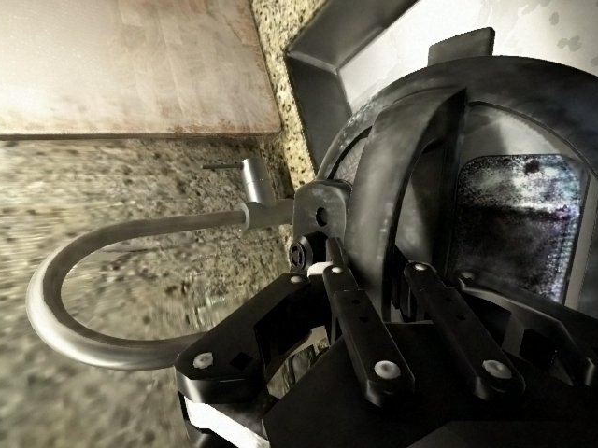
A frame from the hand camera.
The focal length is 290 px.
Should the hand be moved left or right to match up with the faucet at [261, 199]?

left

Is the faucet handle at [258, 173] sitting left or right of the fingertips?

left

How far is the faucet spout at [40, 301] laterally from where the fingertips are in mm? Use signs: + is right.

-240

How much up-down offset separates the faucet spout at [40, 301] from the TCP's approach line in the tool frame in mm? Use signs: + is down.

62

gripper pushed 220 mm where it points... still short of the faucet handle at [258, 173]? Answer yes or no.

yes

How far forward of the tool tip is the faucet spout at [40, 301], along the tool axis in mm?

49

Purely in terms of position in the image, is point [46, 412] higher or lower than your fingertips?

lower

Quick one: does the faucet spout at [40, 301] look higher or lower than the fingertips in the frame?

lower

